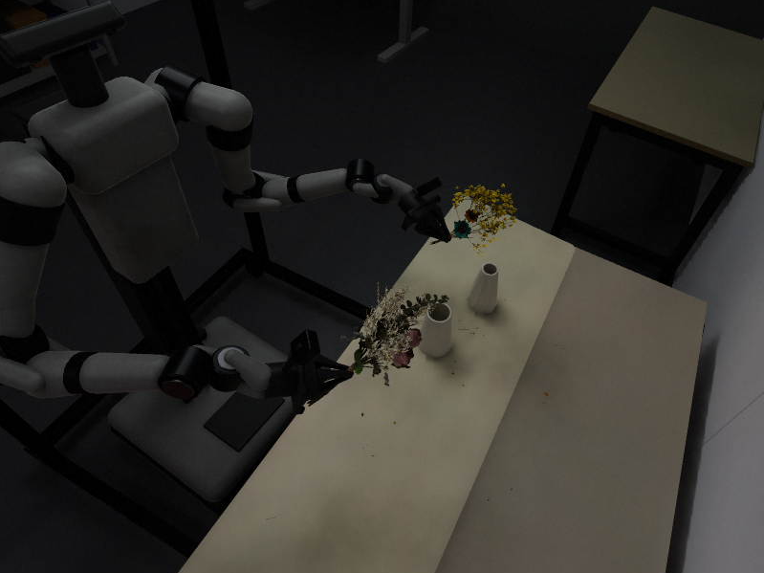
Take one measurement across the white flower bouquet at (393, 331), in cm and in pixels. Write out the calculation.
True size: about 10.6 cm
Opposite edges: (366, 315), (418, 346)
Size in pixels = sqrt((418 - 366)^2 + (346 - 315)^2) = 61 px
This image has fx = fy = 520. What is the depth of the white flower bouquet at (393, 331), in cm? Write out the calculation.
Depth = focal length * true size / size in pixels = 520 * 10.6 / 61 = 90.4 cm
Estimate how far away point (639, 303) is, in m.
1.410
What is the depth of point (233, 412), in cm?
165.2
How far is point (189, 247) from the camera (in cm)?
119.2
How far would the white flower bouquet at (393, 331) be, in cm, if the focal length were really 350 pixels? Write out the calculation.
Depth = focal length * true size / size in pixels = 350 * 10.6 / 61 = 60.8 cm
